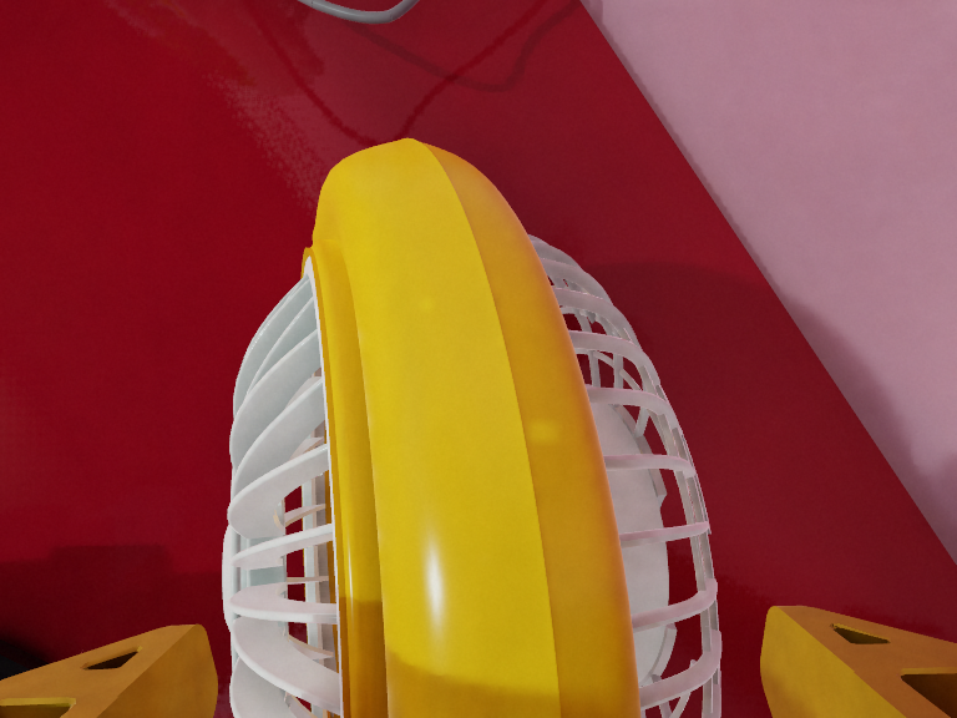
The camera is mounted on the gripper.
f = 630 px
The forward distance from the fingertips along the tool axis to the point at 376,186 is 2.2 inches.
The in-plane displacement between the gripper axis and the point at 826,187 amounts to 7.0 inches right and 1.4 inches up.
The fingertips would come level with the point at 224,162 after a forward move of 11.3 inches.
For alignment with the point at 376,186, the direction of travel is left.
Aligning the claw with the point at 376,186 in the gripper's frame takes 0.8 inches left and 2.3 inches up.
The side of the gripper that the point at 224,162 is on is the left.
